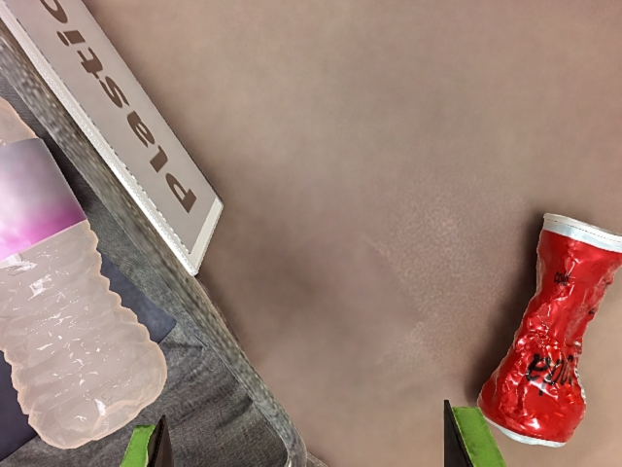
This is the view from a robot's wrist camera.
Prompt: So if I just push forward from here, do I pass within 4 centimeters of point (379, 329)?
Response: no

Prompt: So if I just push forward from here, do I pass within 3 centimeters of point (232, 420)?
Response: no

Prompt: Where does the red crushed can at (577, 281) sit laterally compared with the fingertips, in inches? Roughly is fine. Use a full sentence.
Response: To be in line with the red crushed can at (577, 281), the fingertips should slide 6 inches right.

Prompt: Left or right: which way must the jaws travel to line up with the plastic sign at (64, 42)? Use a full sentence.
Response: To center on the plastic sign at (64, 42), the arm must translate left.

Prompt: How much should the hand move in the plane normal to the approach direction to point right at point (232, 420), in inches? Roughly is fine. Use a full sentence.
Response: To center point (232, 420) on the tool axis, the gripper moves 1 inch left and 3 inches down.

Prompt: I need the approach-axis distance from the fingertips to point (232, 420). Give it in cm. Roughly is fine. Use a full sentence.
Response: The remaining forward travel before the fingers are even with point (232, 420) is 11 centimeters.

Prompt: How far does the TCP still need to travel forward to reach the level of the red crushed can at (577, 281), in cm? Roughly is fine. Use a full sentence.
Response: Projected onto the approach axis, the distance from the fingertips to the red crushed can at (577, 281) comes to 16 centimeters.

